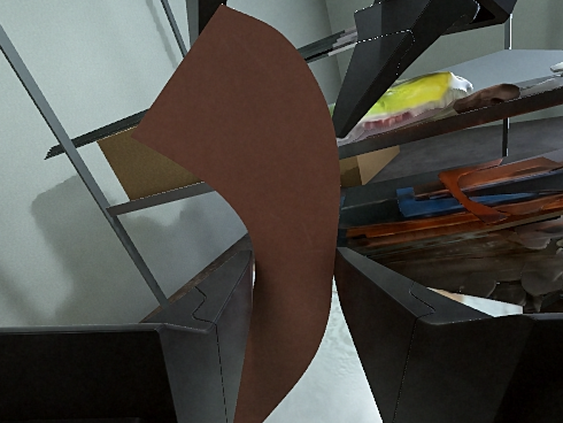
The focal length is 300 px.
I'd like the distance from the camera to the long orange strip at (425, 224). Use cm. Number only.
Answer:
69.5
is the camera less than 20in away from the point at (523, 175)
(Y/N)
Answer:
N
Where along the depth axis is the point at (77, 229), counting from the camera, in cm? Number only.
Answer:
108.2
